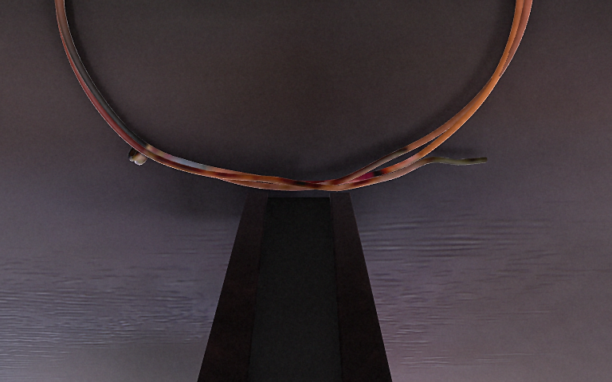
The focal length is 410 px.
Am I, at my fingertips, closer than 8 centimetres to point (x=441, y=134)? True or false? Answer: true
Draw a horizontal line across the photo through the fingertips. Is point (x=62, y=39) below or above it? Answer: above
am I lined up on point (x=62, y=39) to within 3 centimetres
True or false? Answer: false
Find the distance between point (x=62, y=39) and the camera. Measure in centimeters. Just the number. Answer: 7.4
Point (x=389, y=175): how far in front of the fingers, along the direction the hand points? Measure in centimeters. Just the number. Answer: 0.8
